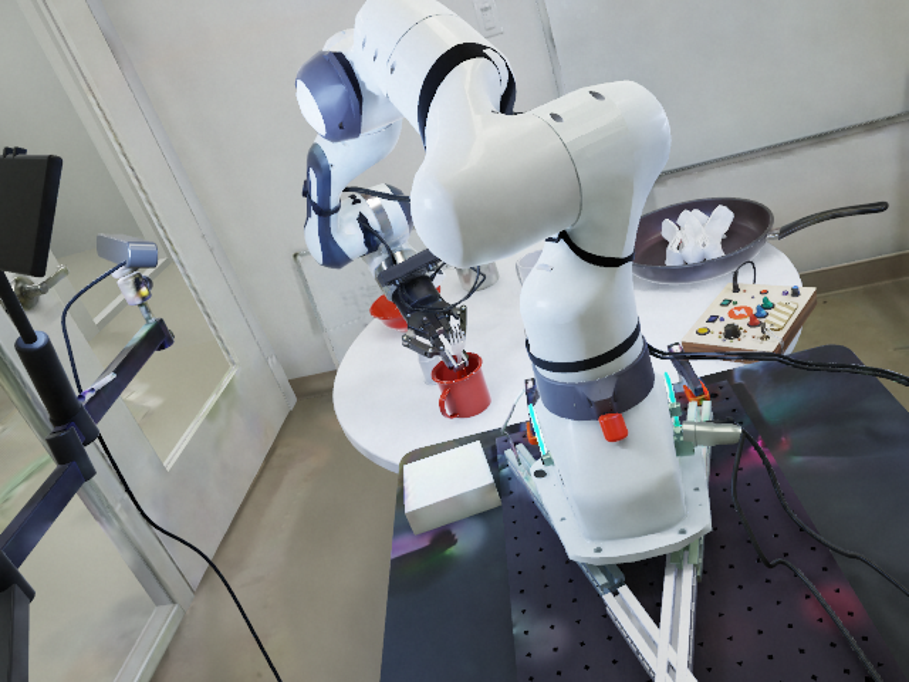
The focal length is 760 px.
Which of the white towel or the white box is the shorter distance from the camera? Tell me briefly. The white box is closer to the camera.
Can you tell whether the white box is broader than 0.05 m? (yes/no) yes
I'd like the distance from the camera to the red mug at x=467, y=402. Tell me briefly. Somewhere near 1.28 m.
